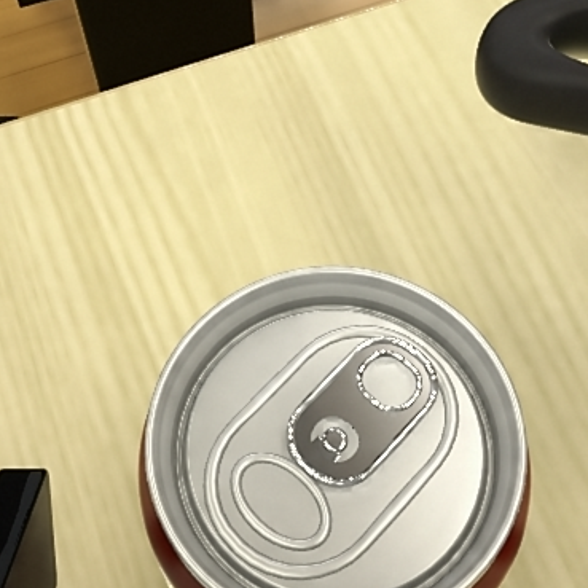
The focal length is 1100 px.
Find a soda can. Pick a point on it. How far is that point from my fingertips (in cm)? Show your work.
Where the fingertips would meet: pixel (334, 473), depth: about 17.4 cm
Soda can: pixel (308, 454), depth: about 15.4 cm
Forward = object depth - fingertip depth = 15.4 - 17.4 = -2.0 cm
Right of the fingertips: about -0.5 cm
Down from the fingertips: about -0.8 cm
Total distance = sqrt(forward^2 + right^2 + down^2) = sqrt((-2.0)^2 + (-0.5)^2 + (-0.8)^2) = 2.2 cm
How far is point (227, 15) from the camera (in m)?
0.648
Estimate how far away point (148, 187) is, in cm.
30.0
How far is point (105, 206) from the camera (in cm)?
29.7
